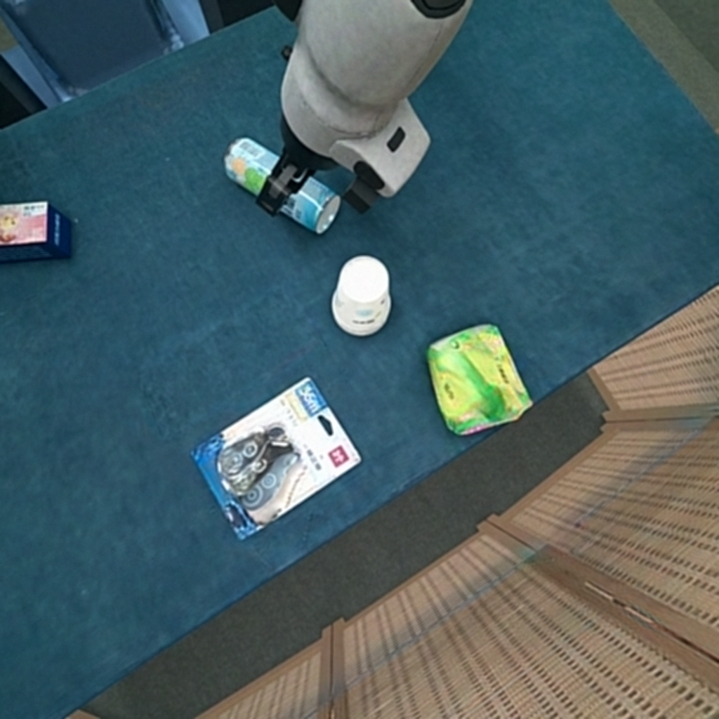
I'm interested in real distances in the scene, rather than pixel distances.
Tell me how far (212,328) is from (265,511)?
0.235m

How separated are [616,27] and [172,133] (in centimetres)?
68.8

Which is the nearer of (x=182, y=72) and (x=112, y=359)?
(x=112, y=359)

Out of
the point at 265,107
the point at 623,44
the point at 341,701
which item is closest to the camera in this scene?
the point at 265,107

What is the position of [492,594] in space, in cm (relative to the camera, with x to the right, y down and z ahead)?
(26.2, 46.3, 84.8)

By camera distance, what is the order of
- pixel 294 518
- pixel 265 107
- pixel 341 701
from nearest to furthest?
pixel 294 518 → pixel 265 107 → pixel 341 701

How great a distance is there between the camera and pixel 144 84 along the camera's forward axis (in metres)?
0.615

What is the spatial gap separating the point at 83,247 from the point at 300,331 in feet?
1.006

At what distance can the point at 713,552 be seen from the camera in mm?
609

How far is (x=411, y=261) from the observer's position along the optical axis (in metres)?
0.576

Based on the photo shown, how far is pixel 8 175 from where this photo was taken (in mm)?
581

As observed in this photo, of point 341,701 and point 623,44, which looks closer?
point 623,44

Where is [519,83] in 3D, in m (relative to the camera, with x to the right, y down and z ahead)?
(0.236, -0.408, 0.637)

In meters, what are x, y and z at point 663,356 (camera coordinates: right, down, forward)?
(0.695, -0.007, 0.985)

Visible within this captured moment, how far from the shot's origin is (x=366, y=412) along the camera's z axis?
1.757 feet

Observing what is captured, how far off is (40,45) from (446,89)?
2.109 feet

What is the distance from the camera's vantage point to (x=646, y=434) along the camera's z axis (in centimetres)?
108.5

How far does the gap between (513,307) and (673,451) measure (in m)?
0.661

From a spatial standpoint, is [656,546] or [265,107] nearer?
[265,107]

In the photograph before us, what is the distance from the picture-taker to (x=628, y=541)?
29.68 inches

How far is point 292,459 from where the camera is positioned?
1.639ft

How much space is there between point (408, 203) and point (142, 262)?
36.4cm

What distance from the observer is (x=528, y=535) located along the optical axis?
0.982 meters
